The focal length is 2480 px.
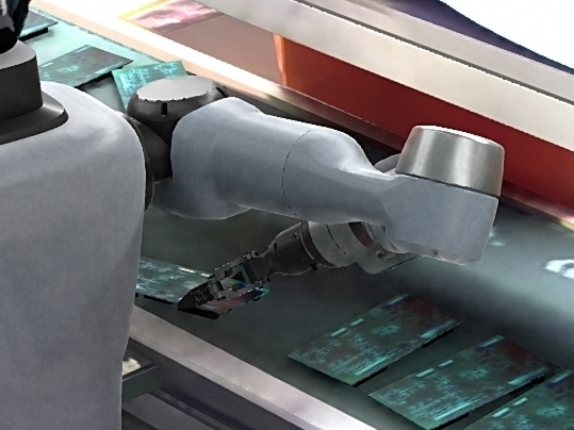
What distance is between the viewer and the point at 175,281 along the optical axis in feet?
8.964

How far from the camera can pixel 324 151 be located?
223.8cm

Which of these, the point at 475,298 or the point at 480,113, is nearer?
the point at 480,113

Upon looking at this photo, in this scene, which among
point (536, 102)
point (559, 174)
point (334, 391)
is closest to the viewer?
point (536, 102)

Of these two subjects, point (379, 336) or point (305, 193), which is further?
point (379, 336)

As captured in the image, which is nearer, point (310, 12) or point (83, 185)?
point (83, 185)

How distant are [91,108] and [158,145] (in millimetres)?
94

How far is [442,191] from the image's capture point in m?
2.128

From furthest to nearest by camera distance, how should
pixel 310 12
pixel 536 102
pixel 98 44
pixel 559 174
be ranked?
pixel 98 44
pixel 559 174
pixel 310 12
pixel 536 102

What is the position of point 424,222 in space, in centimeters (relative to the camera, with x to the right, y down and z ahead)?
(11.8, 0.7, 213.2)

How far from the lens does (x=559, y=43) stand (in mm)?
2230

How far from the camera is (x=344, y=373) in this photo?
8.746 ft

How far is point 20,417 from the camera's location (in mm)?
2311

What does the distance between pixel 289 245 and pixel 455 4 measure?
41.8 cm

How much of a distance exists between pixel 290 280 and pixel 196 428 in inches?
57.64

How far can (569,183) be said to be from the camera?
296.8 centimetres

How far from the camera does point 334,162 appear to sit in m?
2.225

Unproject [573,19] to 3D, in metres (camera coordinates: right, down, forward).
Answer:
(0.264, -0.180, 2.279)

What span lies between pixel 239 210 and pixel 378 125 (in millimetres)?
894

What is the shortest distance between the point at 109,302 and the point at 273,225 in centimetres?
72.9

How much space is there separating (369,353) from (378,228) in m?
0.373

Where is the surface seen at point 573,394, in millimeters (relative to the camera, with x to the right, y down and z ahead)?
(300, 188, 2592)

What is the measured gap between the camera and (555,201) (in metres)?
3.002
